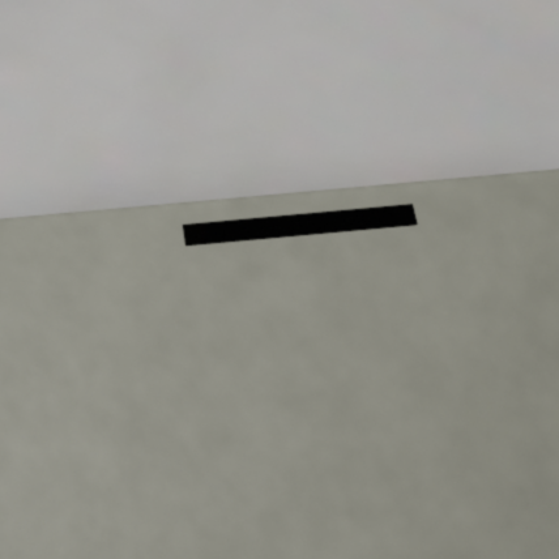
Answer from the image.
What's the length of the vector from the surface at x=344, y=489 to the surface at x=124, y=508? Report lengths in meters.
0.015 m
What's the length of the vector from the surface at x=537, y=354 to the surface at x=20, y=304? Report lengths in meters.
0.038 m
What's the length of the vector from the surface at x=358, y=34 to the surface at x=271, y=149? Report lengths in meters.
0.020 m
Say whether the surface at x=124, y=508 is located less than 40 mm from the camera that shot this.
no
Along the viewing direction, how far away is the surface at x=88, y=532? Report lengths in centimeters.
7.0 cm
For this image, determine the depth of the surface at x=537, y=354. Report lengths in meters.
0.080 m
